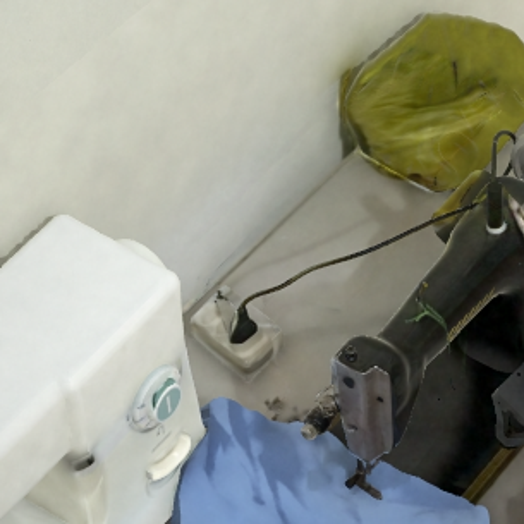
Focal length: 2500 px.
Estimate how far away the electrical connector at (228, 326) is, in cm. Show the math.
Actual size ≈ 9.3 cm
Endpoints: (202, 304), (270, 360)
Apparent size = √((270 − 202)² + (360 − 304)²) = 88 px
Depth = focal length × actual size / apparent size = 2500 × 9.3 / 88 = 264.2 cm
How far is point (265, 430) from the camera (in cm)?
244.3
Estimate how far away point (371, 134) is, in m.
2.715
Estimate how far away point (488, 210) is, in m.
2.394
